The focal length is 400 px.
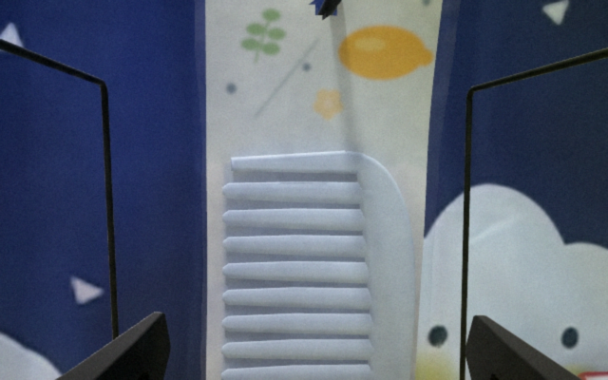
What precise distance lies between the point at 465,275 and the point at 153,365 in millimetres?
225

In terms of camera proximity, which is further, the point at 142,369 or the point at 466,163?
the point at 466,163

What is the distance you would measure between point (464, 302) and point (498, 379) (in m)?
0.192

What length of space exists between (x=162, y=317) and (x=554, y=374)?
0.091 metres

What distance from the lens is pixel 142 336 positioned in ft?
0.312

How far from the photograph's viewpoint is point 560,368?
7.8cm

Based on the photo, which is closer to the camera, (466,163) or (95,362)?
(95,362)

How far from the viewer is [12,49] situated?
14.7 cm

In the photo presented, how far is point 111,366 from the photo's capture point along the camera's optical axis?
0.081 m

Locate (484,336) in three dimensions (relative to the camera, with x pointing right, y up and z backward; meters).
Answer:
(0.044, -0.036, -0.099)

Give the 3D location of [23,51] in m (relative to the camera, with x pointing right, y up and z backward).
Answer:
(-0.107, 0.053, -0.153)

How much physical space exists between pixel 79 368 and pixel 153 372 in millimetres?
26

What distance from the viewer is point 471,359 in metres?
0.107

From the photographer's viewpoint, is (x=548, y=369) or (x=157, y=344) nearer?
(x=548, y=369)

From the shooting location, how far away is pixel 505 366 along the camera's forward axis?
0.088 metres

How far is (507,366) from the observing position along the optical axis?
0.288 feet

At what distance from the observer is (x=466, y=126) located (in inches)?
10.16
